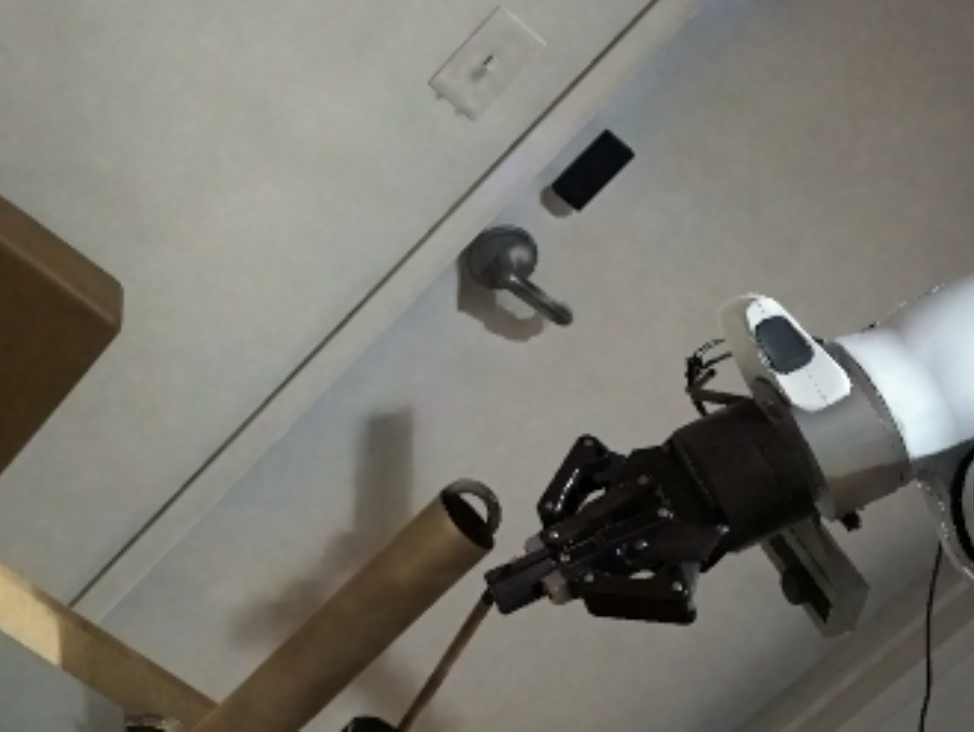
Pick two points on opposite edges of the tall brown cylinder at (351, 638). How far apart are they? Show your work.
Real span: about 4.8 cm
Endpoints: (320, 605), (372, 660)
Span in pixels = sqrt((372 - 320)^2 + (660 - 605)^2) = 76 px
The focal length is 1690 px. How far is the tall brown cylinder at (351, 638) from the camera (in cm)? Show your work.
Distance = focal length * real span / span in pixels = 1690 * 4.8 / 76 = 106.7 cm
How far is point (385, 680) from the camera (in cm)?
234.4
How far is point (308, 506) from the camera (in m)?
2.216
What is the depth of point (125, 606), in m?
2.274
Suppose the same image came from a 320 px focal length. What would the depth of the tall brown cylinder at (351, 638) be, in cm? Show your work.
Distance = focal length * real span / span in pixels = 320 * 4.8 / 76 = 20.2 cm
